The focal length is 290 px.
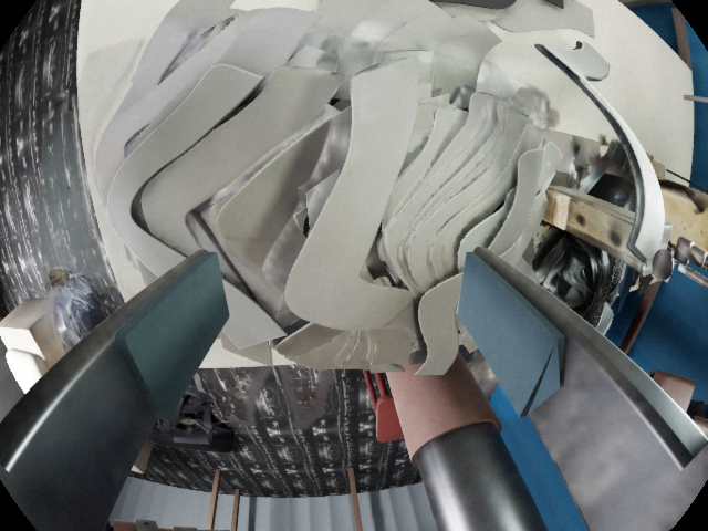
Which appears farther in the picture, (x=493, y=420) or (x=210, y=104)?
(x=493, y=420)

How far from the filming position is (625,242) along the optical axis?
0.17 metres

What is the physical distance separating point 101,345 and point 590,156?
487 mm

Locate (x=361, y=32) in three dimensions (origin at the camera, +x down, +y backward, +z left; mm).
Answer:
(-199, -187, -6)

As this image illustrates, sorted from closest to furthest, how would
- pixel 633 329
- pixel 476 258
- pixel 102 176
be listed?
1. pixel 476 258
2. pixel 102 176
3. pixel 633 329

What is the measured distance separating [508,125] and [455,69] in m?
0.07

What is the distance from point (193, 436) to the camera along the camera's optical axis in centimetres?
135.2

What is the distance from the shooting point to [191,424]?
1.34m

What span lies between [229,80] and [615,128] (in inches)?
11.25

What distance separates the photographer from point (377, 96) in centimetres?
16.7

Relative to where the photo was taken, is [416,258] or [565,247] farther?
[565,247]

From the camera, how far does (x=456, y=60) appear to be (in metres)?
0.20

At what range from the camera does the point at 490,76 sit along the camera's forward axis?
23.7cm

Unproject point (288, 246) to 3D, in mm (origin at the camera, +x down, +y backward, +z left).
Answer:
(-14, -206, 49)

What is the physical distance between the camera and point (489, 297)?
62 mm

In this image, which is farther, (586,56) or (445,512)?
(445,512)

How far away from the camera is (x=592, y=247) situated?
25.7cm

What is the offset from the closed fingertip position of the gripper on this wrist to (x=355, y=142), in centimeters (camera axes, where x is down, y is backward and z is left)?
(-8.4, -8.9, -0.5)

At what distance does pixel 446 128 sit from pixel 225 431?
1986mm

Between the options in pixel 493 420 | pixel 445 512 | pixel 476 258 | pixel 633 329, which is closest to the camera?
pixel 476 258

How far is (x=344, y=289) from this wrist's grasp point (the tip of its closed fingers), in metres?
0.12

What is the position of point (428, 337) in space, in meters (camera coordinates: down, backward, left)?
(0.075, -0.281, -0.077)

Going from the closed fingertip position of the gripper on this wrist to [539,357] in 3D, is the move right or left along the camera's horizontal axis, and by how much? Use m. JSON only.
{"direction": "right", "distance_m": 0.037}

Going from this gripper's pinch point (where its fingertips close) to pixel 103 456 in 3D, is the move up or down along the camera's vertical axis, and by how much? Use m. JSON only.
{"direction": "down", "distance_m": 0.025}

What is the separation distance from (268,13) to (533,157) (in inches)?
10.60

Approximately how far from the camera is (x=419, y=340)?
1.026ft

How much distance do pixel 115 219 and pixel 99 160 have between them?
0.06m
